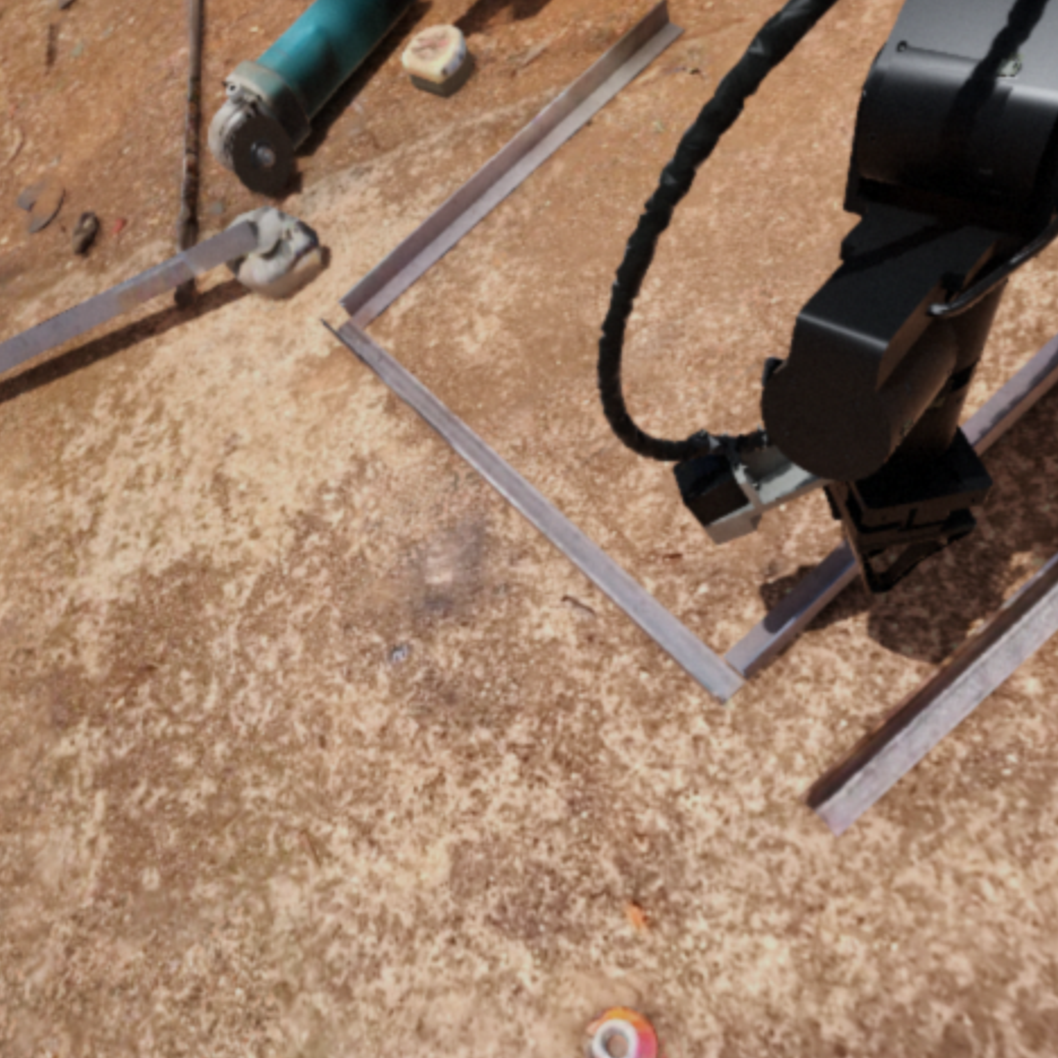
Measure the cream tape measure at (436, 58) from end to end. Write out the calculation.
Real span ≈ 7.7 cm
Edge pixels: (422, 29), (454, 92)
Span in the image = √((454 − 422)² + (92 − 29)²) = 71 px
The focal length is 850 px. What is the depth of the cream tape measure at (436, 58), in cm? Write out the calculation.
Distance from the camera = focal length × real span / span in the image = 850 × 7.7 / 71 = 92.2 cm
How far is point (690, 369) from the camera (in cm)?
68.0
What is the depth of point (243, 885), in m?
0.642
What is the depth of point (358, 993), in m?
0.587
